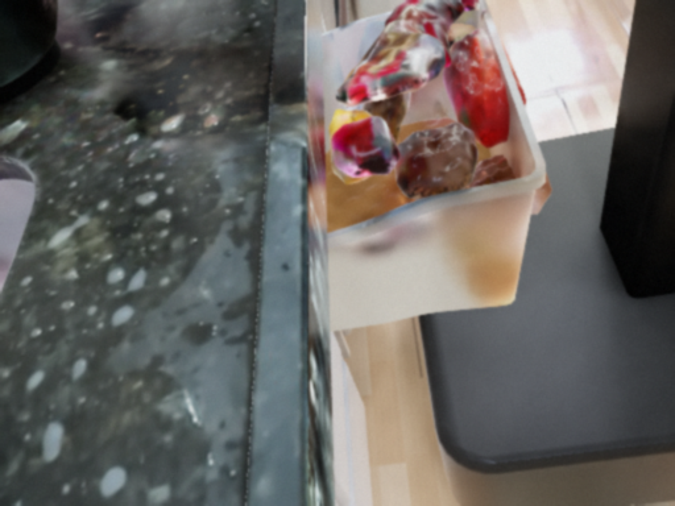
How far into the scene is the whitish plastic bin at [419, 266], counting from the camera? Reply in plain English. Close to 47.5 cm.
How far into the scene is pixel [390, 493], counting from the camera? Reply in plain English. Close to 111.7 cm.
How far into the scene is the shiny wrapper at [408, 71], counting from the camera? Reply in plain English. Close to 40.1 cm.
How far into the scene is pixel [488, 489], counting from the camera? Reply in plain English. Close to 85.2 cm.
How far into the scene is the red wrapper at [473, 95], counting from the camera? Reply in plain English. Close to 47.3 cm.
